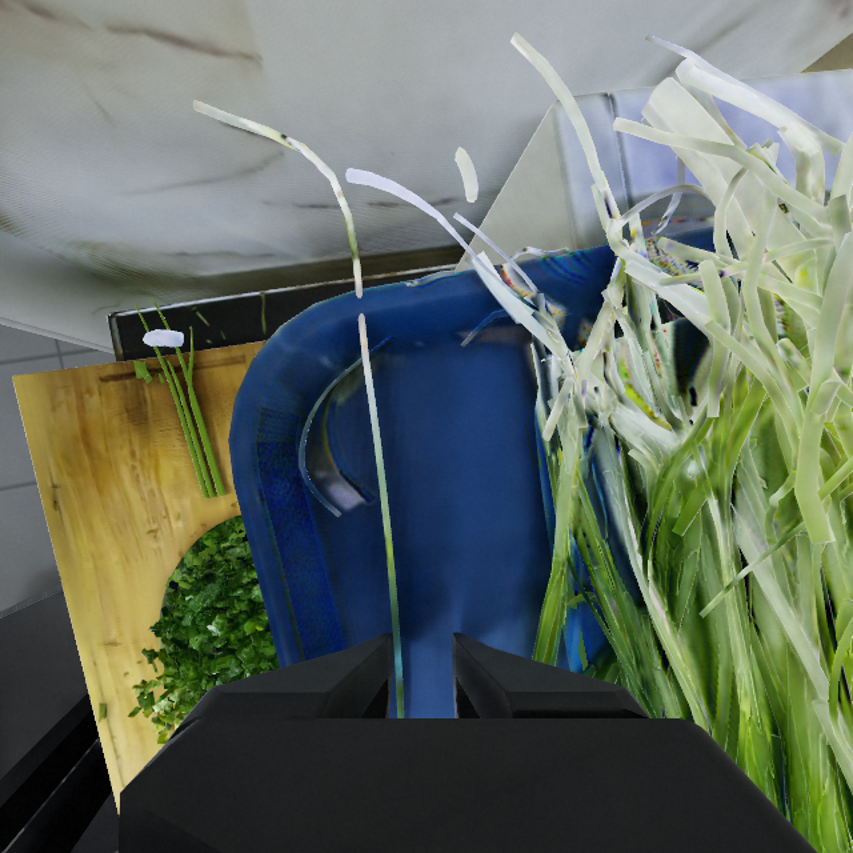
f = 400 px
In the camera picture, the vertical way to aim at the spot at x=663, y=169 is up.
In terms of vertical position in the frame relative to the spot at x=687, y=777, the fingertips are further up.
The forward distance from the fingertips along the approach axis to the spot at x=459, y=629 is 0.3 inches.
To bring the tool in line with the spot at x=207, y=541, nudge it left.
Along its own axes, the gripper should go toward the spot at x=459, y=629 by 0.5 inches to the right and 0.1 inches up.
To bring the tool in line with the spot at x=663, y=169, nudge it right.
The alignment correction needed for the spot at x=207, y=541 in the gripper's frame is 7.0 inches to the left and 0.9 inches down.
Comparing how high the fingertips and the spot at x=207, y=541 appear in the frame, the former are lower.
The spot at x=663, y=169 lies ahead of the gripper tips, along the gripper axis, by 0.6 inches.
